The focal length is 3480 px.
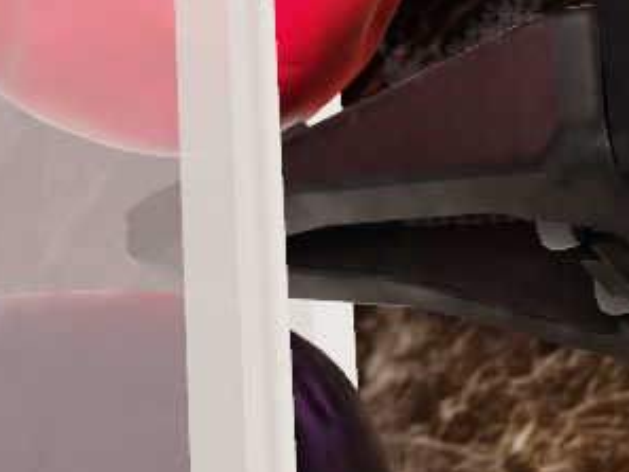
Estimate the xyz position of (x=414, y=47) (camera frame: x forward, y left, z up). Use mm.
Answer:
(487, -14, 26)

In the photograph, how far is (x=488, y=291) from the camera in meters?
0.44

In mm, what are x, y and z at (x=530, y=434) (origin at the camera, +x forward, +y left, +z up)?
(462, -29, -26)

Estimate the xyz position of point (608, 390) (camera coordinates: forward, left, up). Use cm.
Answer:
(46.5, -3.9, -2.1)

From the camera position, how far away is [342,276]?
440 millimetres

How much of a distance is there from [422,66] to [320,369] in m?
0.10

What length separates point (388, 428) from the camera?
462 mm

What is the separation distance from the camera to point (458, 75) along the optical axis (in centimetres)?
40.2

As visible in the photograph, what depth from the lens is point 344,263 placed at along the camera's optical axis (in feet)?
1.45

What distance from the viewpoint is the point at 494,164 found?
15.46 inches

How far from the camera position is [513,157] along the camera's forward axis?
0.39 m

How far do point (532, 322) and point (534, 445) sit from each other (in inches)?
1.13

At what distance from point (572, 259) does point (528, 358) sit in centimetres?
3.2

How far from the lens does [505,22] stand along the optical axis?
19.27 inches

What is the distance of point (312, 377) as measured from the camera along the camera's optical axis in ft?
1.28
